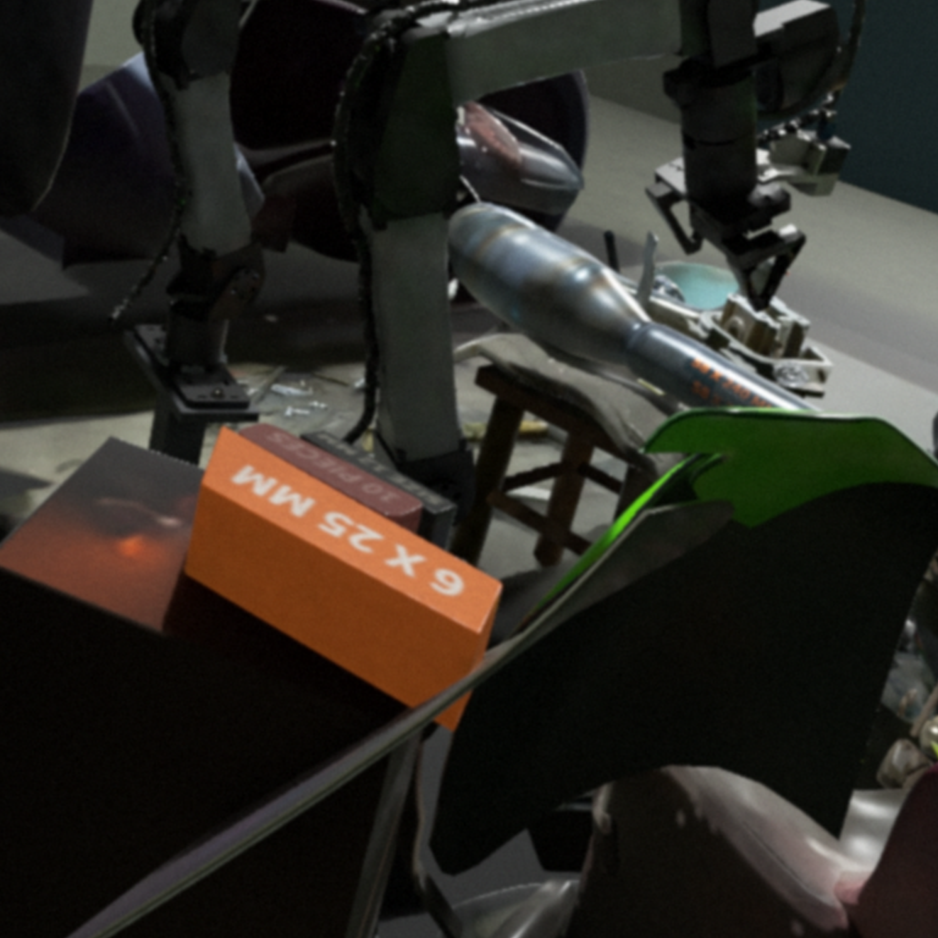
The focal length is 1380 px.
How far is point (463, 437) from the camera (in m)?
1.05
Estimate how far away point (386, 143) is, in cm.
92.5
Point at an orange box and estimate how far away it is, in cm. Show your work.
Position in the image: (324, 576)
Opposite edges: (297, 639), (370, 510)
Size in pixels = √((370 − 297)² + (639 − 510)²) = 148 px
Physical size ≈ 6.5 cm
Distance = focal length × physical size ÷ size in pixels = 1380 × 6.5 ÷ 148 = 60.6 cm
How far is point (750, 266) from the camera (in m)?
1.07
